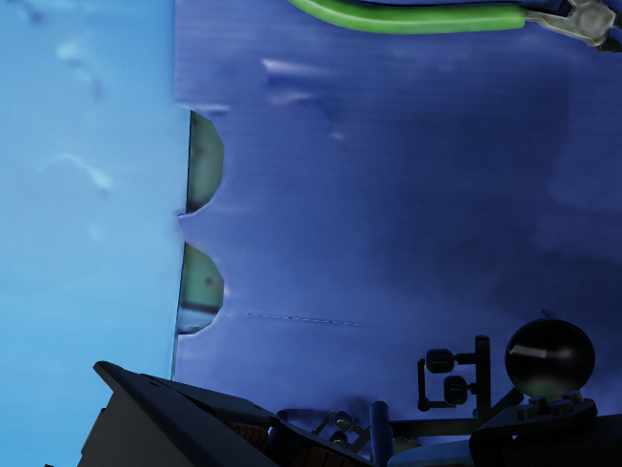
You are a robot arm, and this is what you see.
(1) Which of the black plastic sprue @ (531, 368) and the green side cutters @ (586, 10) is at the greater distance from the camera?
Solution: Looks like the green side cutters.
(2) Which of pixel (221, 456) and pixel (451, 204) is at the greater distance from the camera?
Solution: Looks like pixel (451, 204).
(3) Kindly provide the distance between the green side cutters @ (586, 10) and the black plastic sprue @ (531, 368).
Solution: Around 11.9cm, point to point.
(4) Depth reading at pixel (242, 381)?
Solution: 26.1cm.
(5) From where this photo was taken, how far away is pixel (361, 18)?
Solution: Approximately 21.5cm.
